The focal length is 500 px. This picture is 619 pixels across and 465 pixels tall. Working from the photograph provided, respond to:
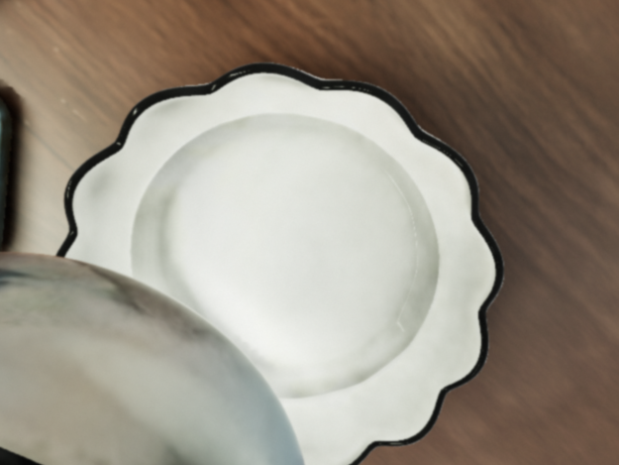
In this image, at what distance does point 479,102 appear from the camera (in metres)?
0.181

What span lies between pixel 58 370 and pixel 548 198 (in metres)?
0.181

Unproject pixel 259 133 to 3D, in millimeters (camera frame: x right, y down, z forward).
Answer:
(-18, -36, 183)

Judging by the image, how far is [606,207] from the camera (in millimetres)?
191

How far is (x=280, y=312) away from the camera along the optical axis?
0.203 meters

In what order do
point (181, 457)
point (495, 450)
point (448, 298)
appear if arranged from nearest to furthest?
point (181, 457)
point (448, 298)
point (495, 450)

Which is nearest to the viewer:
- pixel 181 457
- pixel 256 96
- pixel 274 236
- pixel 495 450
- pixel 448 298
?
pixel 181 457

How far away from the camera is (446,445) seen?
8.87 inches

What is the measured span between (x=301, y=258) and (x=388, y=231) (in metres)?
0.035

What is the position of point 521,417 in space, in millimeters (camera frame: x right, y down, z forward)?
(94, 82, 219)

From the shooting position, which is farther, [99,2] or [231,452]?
[99,2]

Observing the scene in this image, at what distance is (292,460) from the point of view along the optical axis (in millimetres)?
92

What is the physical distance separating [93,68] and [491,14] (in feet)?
0.466

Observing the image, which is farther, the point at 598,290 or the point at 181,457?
the point at 598,290

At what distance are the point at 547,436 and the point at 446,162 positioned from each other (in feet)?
0.489

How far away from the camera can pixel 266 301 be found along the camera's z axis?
0.202m

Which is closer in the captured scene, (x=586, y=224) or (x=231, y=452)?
(x=231, y=452)

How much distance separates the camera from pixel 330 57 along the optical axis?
0.179 metres

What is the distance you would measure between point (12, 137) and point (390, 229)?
14.7 centimetres

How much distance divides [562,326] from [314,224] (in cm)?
11.2

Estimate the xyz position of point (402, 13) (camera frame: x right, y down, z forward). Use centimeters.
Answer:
(3.2, -7.6, 17.3)

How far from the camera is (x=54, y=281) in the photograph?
0.081 metres

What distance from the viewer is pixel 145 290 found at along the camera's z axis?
8.6 centimetres
